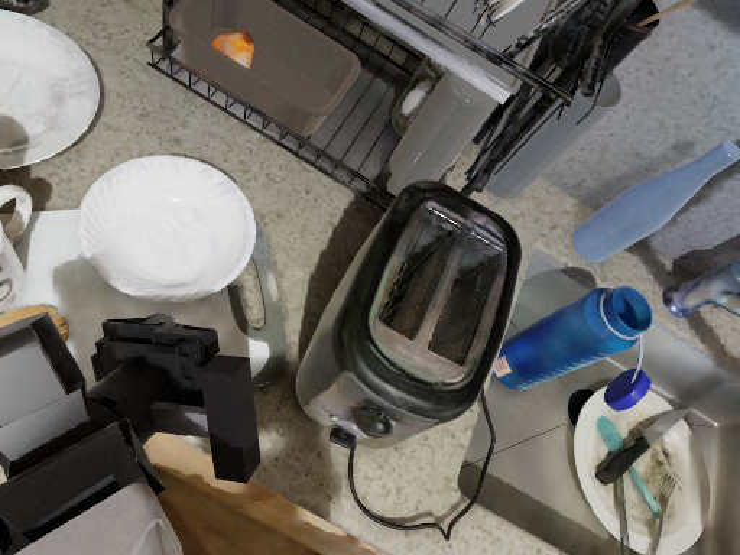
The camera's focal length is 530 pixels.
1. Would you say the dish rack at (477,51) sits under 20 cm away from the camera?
nope
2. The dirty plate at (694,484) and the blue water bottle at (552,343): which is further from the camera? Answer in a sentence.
Measured from the camera, the farther of the dirty plate at (694,484) and the blue water bottle at (552,343) is the dirty plate.
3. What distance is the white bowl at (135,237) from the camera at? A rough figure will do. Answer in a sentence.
Measured from the camera, the white bowl at (135,237) is 60 cm away.
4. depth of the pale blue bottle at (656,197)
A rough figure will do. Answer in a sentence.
Along the camera's viewing axis, the pale blue bottle at (656,197) is 71 cm out.
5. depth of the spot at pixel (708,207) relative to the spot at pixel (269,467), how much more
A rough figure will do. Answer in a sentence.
Relative to the camera, the spot at pixel (708,207) is deeper than the spot at pixel (269,467) by 24 cm.
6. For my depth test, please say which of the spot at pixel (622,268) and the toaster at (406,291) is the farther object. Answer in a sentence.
When the spot at pixel (622,268) and the toaster at (406,291) are compared by camera distance, the farther is the spot at pixel (622,268).
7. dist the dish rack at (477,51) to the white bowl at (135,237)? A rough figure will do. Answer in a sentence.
The distance from the dish rack at (477,51) to the white bowl at (135,237) is 42 cm.
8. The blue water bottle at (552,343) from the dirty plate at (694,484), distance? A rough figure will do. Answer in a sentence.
In the real scene, the blue water bottle at (552,343) and the dirty plate at (694,484) are separated by 42 cm, point to point.
